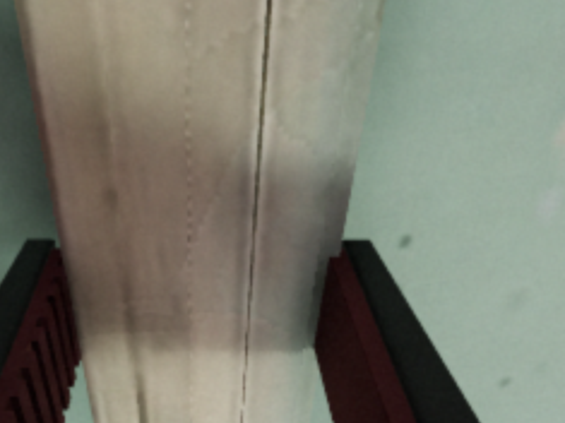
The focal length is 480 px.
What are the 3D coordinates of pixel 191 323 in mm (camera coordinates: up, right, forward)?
(-19, -17, 83)

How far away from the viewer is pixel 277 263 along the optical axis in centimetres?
7.8

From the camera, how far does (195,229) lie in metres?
0.072

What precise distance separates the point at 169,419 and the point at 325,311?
0.132 ft

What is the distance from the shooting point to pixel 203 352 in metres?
0.087

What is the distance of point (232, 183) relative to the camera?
6.8 centimetres

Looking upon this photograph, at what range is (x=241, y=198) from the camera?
0.230 feet

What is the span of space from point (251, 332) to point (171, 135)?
0.040 metres

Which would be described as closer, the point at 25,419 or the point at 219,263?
the point at 25,419

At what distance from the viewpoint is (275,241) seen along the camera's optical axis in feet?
0.246

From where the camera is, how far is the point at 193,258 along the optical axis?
0.246ft

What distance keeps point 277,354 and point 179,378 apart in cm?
1.9

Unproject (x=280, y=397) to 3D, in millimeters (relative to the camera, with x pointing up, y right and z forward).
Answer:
(-35, -3, 97)

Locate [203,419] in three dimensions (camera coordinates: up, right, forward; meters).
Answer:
(-0.041, -0.018, 0.098)

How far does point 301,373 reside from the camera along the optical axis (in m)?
0.096

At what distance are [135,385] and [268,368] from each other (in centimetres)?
2.5

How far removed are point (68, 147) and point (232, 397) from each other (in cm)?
5.9

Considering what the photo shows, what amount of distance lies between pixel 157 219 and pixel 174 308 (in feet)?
0.059

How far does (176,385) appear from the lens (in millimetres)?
90
